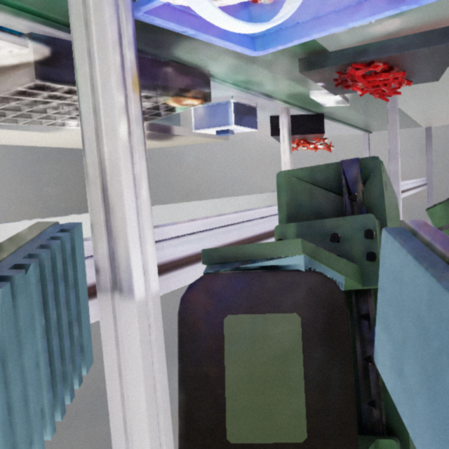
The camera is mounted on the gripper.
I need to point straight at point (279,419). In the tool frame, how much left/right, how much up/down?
Right by 1.0 centimeters; down by 3.3 centimeters.
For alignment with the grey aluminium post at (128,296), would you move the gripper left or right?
Left.
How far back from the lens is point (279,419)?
10.6 centimeters.
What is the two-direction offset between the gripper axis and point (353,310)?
Right by 4.3 centimeters; down by 4.6 centimeters.
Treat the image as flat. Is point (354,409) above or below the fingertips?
Below.
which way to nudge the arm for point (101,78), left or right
Left.
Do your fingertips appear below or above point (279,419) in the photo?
Above.
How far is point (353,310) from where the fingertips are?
11.9 centimeters.
